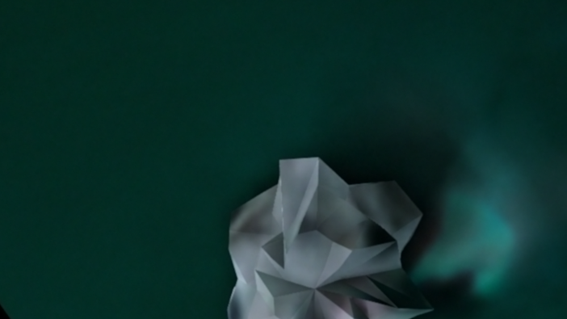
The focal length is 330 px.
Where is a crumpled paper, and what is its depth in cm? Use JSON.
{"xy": [300, 269], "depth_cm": 11.2}
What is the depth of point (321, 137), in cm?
15.6
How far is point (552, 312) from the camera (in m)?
0.155
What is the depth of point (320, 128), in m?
0.156
